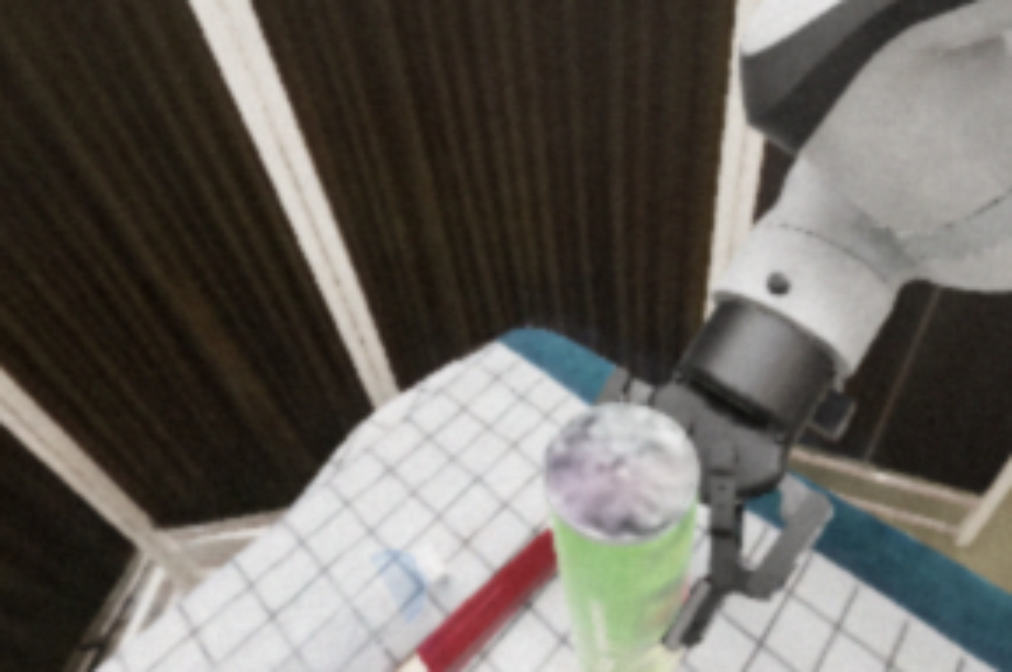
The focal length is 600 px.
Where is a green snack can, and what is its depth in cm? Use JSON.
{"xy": [646, 596], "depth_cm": 26.2}
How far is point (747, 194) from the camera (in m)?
0.90
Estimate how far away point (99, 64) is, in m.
0.64
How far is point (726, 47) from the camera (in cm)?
77.5
